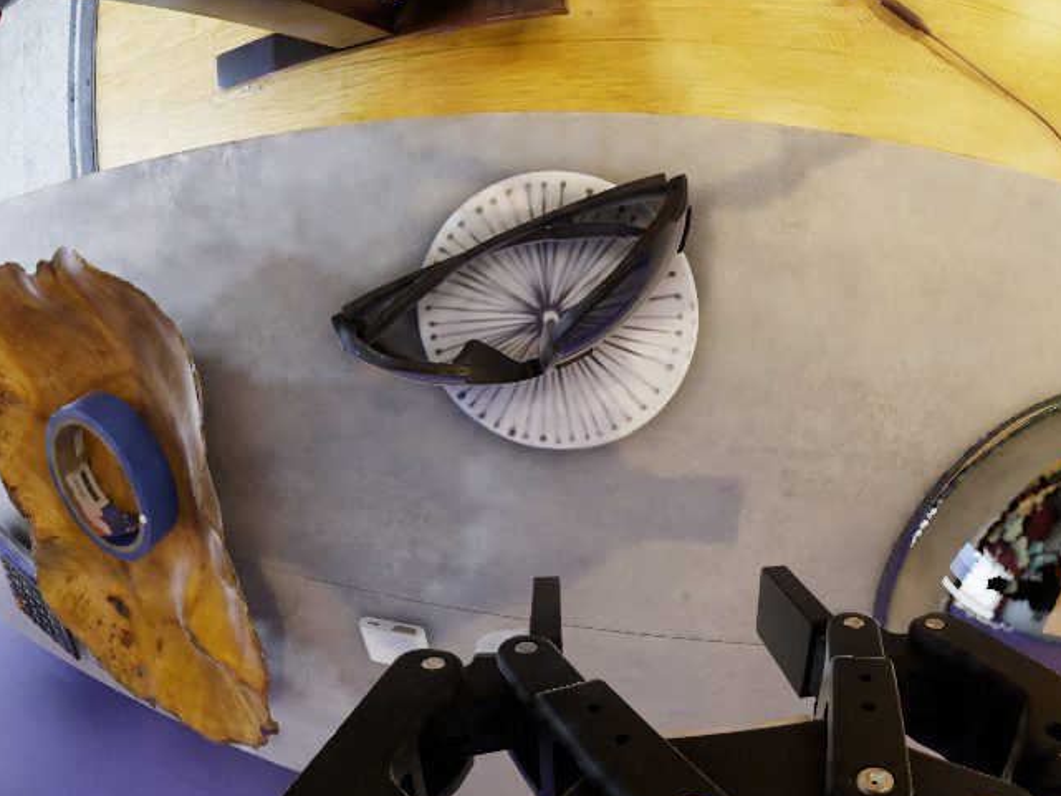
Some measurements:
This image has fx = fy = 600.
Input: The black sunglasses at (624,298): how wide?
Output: I'd estimate 0.050 metres.
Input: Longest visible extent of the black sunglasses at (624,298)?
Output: Maybe 0.110 metres.
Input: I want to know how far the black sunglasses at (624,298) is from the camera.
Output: About 0.176 metres from the camera.
